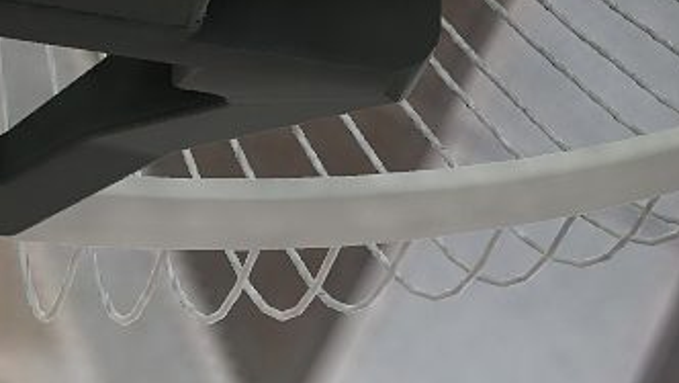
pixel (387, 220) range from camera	44.3 centimetres.
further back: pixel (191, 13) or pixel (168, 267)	Pixel (168, 267).
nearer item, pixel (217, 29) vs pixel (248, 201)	Pixel (217, 29).
